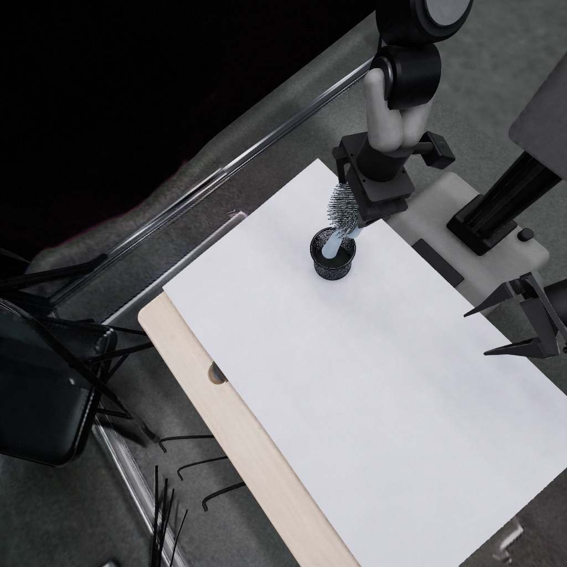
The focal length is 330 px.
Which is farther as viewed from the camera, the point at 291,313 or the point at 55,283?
the point at 55,283

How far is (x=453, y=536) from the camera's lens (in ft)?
1.967

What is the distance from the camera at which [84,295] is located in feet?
5.026

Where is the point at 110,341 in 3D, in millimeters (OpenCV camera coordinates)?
(-547, 183, 1047)

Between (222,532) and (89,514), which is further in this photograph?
(89,514)

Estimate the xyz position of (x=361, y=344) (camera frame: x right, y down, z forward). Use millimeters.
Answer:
(166, 130, 703)

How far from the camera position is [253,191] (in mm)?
1545

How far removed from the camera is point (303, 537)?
65.2cm

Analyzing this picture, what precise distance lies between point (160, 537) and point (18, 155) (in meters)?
1.411

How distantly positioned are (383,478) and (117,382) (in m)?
1.189

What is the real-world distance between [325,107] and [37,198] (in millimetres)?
1300

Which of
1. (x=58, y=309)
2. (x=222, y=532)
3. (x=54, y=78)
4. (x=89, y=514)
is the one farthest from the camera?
(x=58, y=309)

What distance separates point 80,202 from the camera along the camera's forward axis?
1.348 m

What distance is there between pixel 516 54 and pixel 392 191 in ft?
5.717

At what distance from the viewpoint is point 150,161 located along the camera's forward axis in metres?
1.382

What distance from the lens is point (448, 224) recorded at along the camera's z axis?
115.7 centimetres

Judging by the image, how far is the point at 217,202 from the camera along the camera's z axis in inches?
61.25
